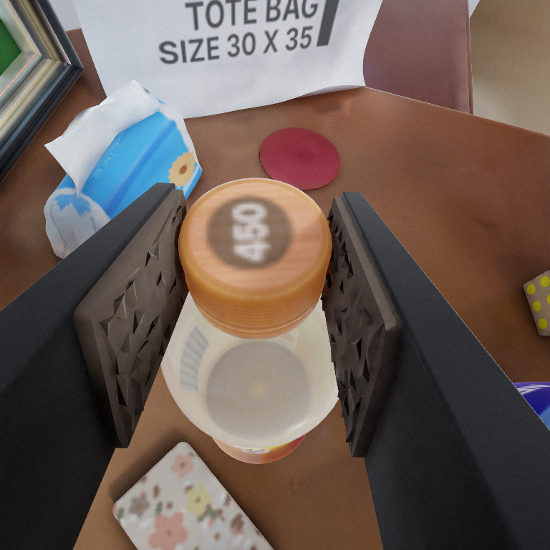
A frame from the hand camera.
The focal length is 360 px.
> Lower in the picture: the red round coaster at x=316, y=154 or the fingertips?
The fingertips are lower in the picture.
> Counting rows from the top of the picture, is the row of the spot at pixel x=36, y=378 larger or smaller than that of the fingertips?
The row number is larger for the spot at pixel x=36, y=378.
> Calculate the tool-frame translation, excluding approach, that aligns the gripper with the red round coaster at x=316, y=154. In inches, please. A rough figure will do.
Go 2 inches right and 2 inches down.
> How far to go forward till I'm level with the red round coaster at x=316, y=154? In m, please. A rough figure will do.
0.36 meters in the pointing direction.
